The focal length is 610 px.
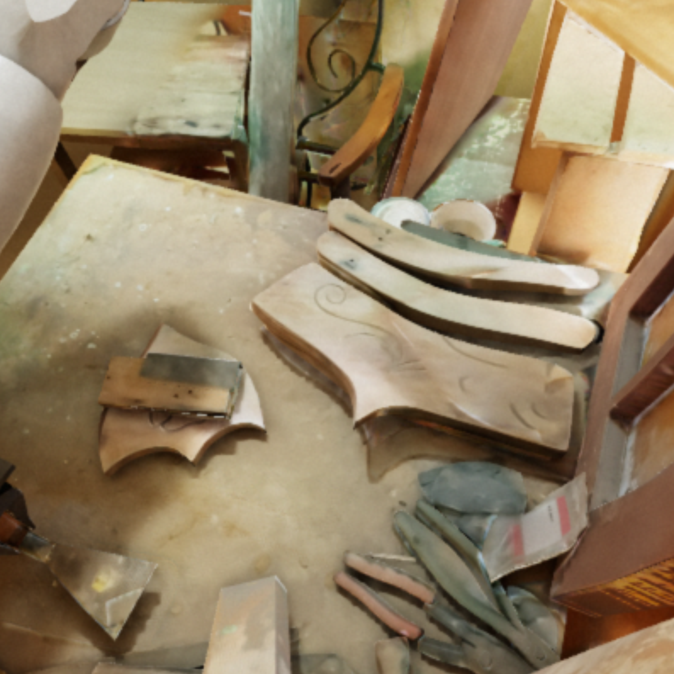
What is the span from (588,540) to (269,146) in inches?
35.76

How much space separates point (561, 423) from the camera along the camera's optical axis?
0.638m

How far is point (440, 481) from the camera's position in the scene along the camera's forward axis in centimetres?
64.9

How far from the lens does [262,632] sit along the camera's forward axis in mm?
492

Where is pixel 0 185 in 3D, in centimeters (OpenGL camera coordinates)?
(-26.9, 11.9, -47.6)

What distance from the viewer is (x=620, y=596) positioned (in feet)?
1.544

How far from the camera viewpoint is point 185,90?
118.4 centimetres

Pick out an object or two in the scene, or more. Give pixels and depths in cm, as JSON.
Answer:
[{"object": "orange handled scraper", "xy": [124, 579], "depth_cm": 59.1}]

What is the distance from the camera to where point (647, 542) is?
407 mm

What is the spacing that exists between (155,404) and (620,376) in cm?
48.9

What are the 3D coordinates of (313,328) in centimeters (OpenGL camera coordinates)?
(-3.1, 0.8, -71.6)

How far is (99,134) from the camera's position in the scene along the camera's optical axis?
45.44 inches

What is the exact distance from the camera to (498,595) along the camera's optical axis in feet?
1.905

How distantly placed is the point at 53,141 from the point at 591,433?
575mm
